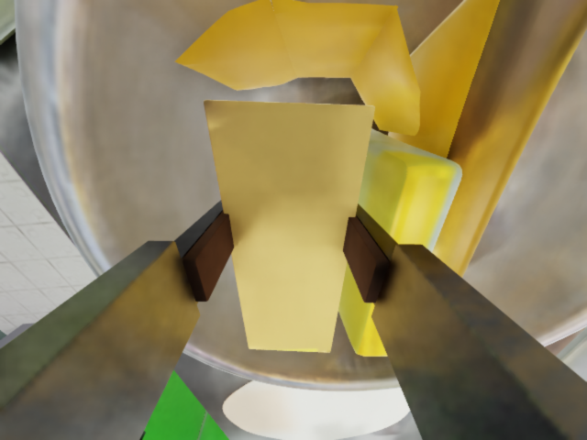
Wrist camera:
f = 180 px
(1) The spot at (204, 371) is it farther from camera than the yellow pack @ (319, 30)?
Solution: yes
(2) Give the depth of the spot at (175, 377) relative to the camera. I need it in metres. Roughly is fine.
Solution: about 1.31 metres
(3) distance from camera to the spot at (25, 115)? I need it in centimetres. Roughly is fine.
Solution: about 14 centimetres
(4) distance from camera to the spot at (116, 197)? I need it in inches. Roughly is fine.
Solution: about 3 inches
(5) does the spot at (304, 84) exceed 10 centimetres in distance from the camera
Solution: yes
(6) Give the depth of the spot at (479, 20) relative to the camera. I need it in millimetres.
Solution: about 61 millimetres
